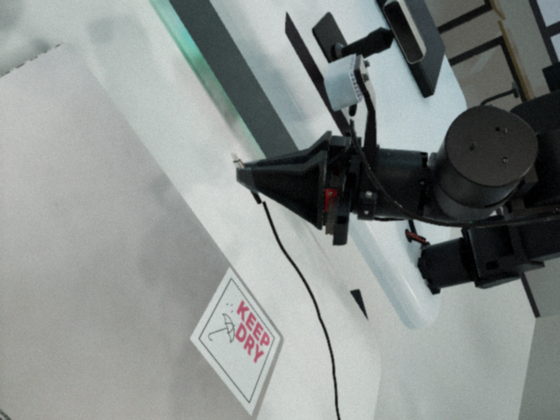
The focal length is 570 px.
In the real scene, point (x=465, y=129) and point (x=425, y=94) are separated by 667 mm, point to point.
Comparing how far point (x=206, y=265) and point (x=425, y=94) are from the camera, the nearer is point (x=206, y=265).
Between point (x=116, y=182) and point (x=206, y=265), the distance is 106 mm.
From the viewpoint of this photo, point (x=116, y=182) is 420 mm away.
In the real scene, point (x=430, y=138) and point (x=221, y=392) are separated by 683 mm, point to point.
Relative to the camera, point (x=430, y=138) sits at a depth of 991 mm.
